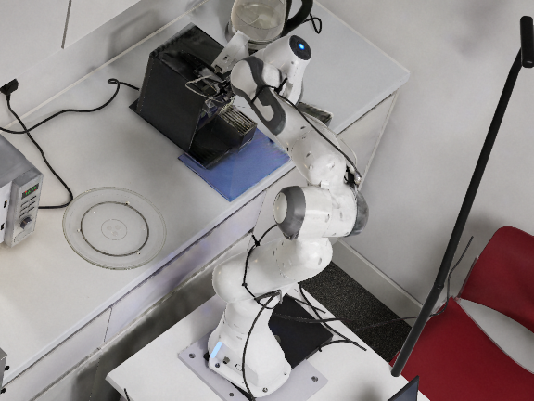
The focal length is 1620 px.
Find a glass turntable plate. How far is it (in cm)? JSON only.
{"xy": [124, 264], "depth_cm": 406.4}
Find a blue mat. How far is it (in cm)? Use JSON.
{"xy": [235, 179], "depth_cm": 431.7}
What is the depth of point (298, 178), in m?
4.547
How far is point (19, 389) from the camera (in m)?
3.940
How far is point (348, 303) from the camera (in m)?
5.275
